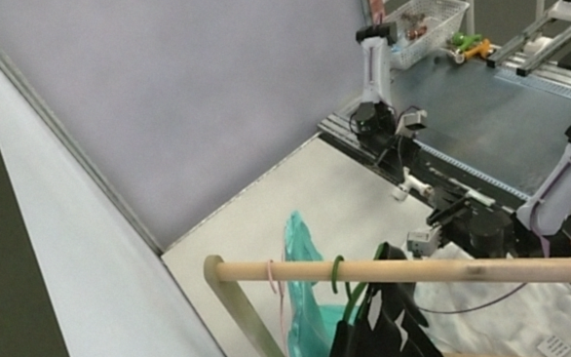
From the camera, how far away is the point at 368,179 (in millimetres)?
1549

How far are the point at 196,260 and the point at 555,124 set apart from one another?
3.652ft

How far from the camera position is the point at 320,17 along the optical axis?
160.1cm

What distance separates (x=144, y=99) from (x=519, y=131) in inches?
42.64

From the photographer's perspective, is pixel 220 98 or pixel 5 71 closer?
pixel 5 71

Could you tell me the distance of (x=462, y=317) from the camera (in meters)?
1.142

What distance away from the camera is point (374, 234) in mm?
1402

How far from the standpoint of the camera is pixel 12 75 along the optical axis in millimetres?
1074

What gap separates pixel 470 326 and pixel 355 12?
105.8cm

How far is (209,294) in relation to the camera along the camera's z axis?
1414 millimetres

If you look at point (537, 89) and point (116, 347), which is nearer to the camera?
point (116, 347)

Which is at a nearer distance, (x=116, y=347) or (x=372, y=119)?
(x=116, y=347)

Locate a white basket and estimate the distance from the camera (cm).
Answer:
(398, 64), 182.0 cm

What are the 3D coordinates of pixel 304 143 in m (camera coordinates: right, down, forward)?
(0.060, -0.124, 1.787)

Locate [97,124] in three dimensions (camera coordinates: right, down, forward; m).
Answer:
(-0.533, -0.155, 1.288)

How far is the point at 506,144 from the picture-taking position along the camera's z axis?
1.488 m

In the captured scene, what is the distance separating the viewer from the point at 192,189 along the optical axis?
1598 millimetres

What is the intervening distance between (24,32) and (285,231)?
31.13 inches
